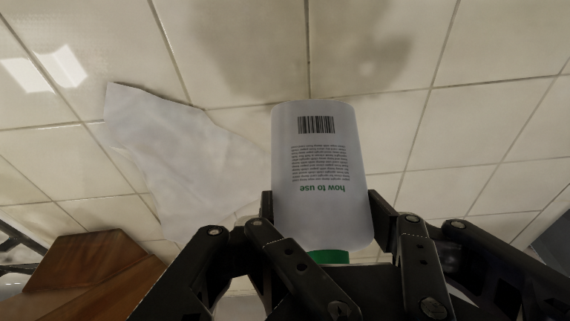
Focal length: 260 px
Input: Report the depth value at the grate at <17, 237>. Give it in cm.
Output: around 41.0 cm
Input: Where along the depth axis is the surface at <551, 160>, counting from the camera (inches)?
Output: around 12.3 in
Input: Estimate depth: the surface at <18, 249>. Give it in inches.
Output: around 18.9 in
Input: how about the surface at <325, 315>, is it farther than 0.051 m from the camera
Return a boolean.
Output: true
